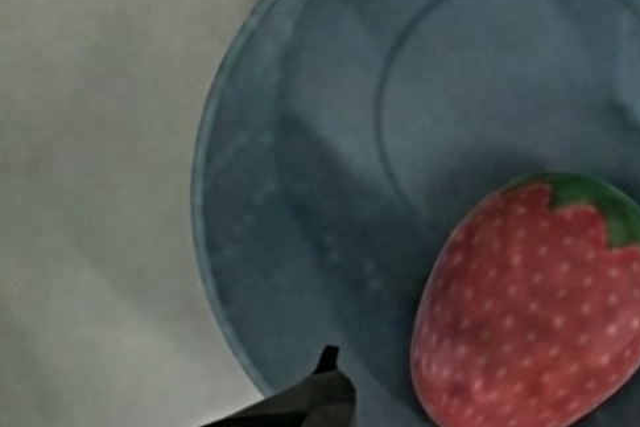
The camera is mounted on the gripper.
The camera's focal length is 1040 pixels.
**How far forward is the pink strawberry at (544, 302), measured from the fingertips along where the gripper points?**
2.2 cm

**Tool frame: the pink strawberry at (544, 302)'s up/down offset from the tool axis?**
1.2 cm up

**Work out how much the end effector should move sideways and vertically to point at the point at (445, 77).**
1.6 cm to the left and 5.2 cm up

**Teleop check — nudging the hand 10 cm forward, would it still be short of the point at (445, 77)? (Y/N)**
N

